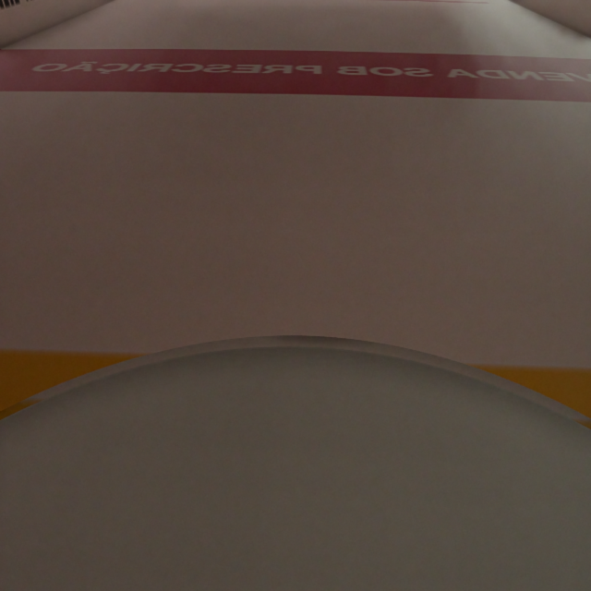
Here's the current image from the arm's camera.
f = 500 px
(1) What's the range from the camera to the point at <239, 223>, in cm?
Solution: approx. 2.4 cm
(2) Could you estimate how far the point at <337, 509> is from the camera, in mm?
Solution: approx. 36 mm
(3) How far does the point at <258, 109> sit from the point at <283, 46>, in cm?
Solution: approx. 2.2 cm
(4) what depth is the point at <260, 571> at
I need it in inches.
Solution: approx. 1.3 in
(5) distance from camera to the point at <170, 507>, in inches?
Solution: approx. 1.4 in
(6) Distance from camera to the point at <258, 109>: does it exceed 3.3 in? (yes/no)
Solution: no
